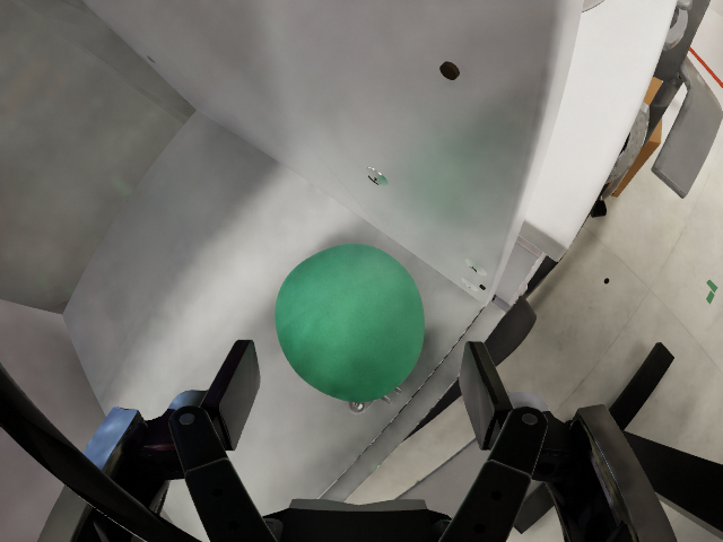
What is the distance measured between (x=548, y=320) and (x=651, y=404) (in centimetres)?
41.3

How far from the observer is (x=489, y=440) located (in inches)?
3.78

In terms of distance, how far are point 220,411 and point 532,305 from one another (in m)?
0.933

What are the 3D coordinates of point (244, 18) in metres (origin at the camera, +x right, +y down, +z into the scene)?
(-0.025, -0.055, 0.060)

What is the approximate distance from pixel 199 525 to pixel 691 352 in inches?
46.65

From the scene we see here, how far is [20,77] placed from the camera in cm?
13.0

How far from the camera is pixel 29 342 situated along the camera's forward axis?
7.68 inches

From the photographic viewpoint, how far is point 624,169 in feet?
0.857

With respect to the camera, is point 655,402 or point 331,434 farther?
point 655,402

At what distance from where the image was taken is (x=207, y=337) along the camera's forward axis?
0.201 m

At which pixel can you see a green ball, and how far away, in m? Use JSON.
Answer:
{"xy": [357, 305], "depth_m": 0.120}

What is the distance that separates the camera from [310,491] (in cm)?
16.0

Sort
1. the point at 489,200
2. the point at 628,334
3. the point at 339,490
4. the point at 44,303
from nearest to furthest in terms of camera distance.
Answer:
the point at 489,200
the point at 339,490
the point at 44,303
the point at 628,334

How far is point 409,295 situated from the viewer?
13.3 cm

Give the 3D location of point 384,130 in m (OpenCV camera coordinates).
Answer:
(0.005, -0.030, 0.072)

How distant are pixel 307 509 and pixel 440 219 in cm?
8.3

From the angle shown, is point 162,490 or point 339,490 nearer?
point 162,490

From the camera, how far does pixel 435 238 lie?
4.82 inches
